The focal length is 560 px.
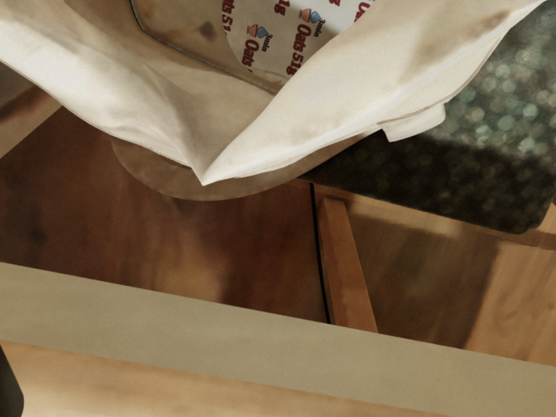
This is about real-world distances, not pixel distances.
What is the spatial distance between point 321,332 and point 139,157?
230mm

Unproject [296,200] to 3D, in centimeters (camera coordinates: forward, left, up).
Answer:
(101.4, -3.4, 1.4)

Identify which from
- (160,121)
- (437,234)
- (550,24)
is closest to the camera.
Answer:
(160,121)

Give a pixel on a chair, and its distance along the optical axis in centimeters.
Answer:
[354,305], 73.2 centimeters

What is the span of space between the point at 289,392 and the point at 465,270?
929mm

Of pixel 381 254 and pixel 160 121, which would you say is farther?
pixel 381 254

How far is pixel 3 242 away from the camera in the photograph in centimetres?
104.9

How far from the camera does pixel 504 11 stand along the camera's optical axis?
0.604ft

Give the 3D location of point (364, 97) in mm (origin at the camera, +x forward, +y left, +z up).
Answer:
(197, -30, 39)

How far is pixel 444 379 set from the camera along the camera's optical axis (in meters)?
0.300

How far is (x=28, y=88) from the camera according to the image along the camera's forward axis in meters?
0.513

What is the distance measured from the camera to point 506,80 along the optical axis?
453 mm

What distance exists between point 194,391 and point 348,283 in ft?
1.888

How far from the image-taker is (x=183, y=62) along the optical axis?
1.335ft

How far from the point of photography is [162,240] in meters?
1.049

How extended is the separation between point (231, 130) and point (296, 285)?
2.862ft

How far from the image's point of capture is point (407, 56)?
195mm

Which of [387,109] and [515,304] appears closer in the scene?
[387,109]
